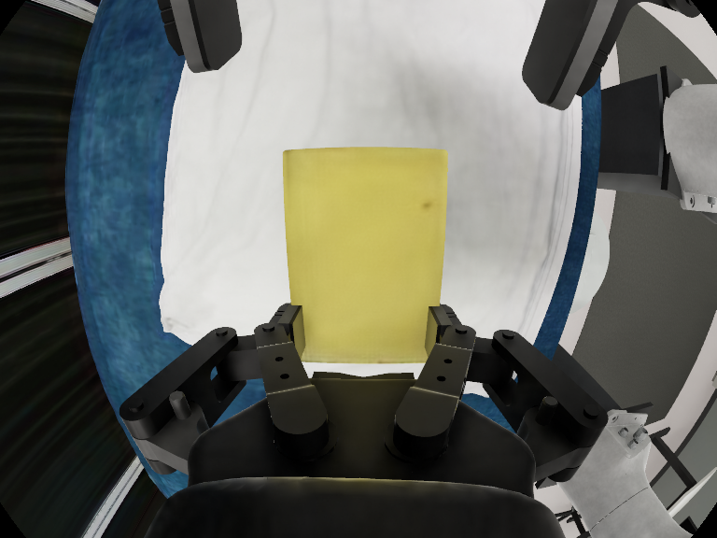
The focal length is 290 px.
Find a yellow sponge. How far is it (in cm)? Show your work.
Pixel: (393, 276)
Endpoints: (286, 255), (444, 255)
Span in pixels = 444 - 286 = 158 px
Actual span ≈ 7.0 cm
Depth = focal length * actual span / span in pixels = 290 * 7.0 / 158 = 12.8 cm
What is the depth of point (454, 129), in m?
0.213
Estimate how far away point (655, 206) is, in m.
0.858
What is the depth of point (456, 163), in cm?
22.1
